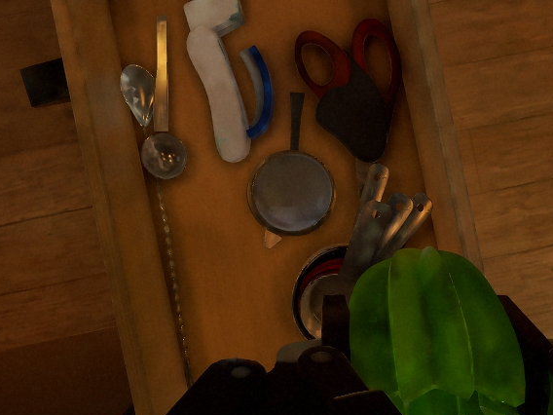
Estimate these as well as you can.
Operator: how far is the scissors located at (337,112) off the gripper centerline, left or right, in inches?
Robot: left: 0.5 in
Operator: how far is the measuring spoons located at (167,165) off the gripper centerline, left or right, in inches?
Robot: left: 6.3 in
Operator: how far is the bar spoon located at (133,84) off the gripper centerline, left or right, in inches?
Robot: left: 7.4 in
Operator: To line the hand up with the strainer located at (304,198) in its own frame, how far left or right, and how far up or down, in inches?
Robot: left: 1.6 in, down: 0.6 in
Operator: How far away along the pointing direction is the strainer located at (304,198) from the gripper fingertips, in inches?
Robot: around 10.5 in
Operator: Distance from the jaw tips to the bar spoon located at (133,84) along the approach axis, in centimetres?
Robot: around 30.9 cm
